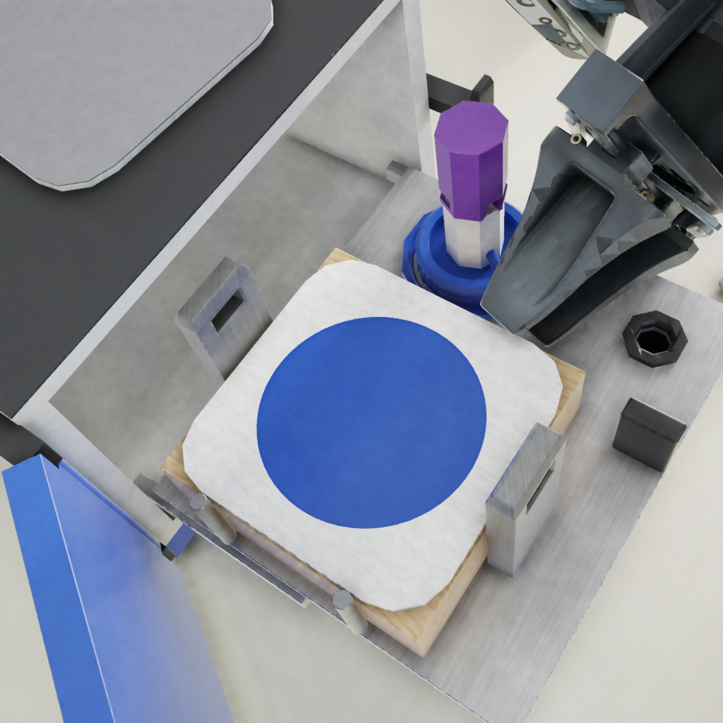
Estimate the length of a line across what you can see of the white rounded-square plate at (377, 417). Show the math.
Actual span ≈ 12.2 cm
Endpoints: (288, 551), (454, 304)
Span in pixels = √((454 − 288)² + (551 − 304)²) = 298 px
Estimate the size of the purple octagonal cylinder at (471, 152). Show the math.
Actual span ≈ 4.9 cm
Endpoints: (471, 101), (471, 220)
Span in pixels = 220 − 101 = 119 px
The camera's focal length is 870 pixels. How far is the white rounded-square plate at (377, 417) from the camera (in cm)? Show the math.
Distance from the camera = focal length × actual span ÷ span in pixels = 870 × 12.2 ÷ 298 = 35.6 cm
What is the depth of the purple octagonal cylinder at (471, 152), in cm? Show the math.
Distance from the camera = focal length × actual span ÷ span in pixels = 870 × 4.9 ÷ 119 = 35.8 cm
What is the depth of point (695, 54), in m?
0.310
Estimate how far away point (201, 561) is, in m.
0.429
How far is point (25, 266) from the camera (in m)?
0.309
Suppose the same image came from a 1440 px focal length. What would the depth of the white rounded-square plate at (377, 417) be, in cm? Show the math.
Distance from the camera = focal length × actual span ÷ span in pixels = 1440 × 12.2 ÷ 298 = 59.0 cm
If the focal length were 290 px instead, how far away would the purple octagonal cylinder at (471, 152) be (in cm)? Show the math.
Distance from the camera = focal length × actual span ÷ span in pixels = 290 × 4.9 ÷ 119 = 11.9 cm
